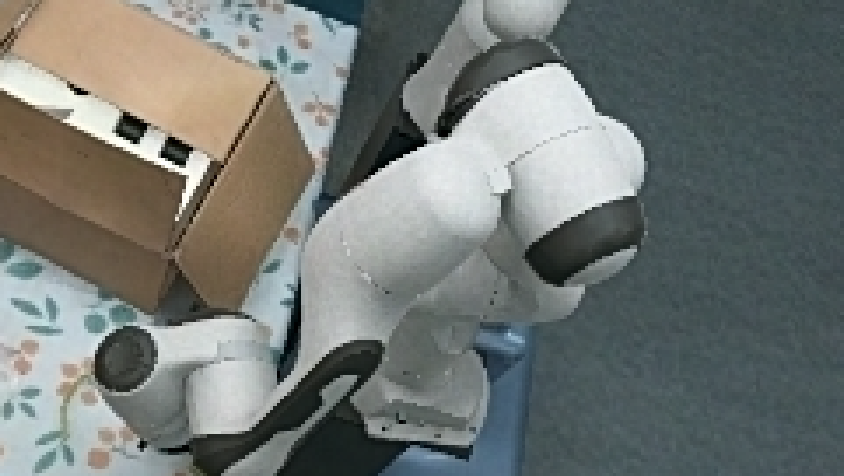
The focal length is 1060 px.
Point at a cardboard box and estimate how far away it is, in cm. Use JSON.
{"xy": [127, 211], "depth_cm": 125.5}
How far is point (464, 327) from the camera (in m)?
1.30
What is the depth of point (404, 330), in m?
1.29
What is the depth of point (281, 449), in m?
1.03
